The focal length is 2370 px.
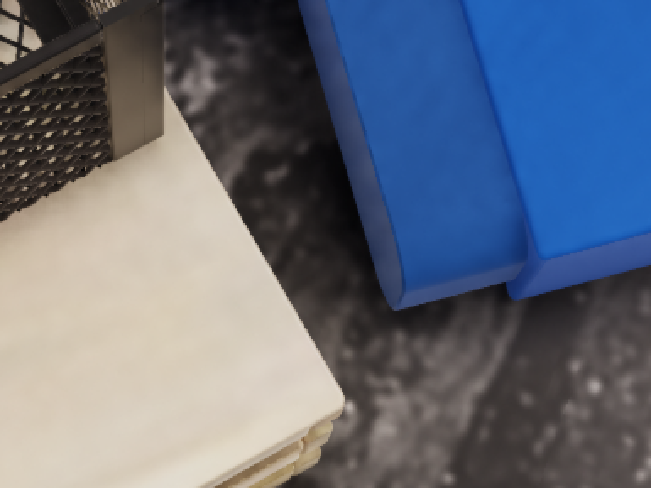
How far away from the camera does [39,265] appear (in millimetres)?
317

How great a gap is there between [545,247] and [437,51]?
0.113 feet

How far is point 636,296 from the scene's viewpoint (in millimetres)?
384

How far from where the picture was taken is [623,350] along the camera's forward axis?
38.2cm

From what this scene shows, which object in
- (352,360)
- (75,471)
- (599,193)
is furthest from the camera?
(352,360)

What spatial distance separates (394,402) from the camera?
377 mm

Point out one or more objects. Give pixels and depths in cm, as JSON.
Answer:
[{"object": "blue building block", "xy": [492, 90], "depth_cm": 35.6}, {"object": "black mesh tray", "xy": [119, 59], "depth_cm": 27.7}]

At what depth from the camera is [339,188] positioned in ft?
1.26

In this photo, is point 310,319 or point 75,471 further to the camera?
point 310,319

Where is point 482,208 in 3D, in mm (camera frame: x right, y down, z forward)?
(23, -5, 353)

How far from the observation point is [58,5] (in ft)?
1.06

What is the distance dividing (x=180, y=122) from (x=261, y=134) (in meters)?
0.06

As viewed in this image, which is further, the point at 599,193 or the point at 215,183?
the point at 599,193

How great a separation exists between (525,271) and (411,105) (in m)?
0.03

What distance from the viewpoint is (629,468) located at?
377mm

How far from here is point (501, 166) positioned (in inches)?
13.98

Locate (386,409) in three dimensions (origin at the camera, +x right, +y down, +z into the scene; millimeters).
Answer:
(10, 26, 377)

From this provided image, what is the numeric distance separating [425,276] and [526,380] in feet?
0.11
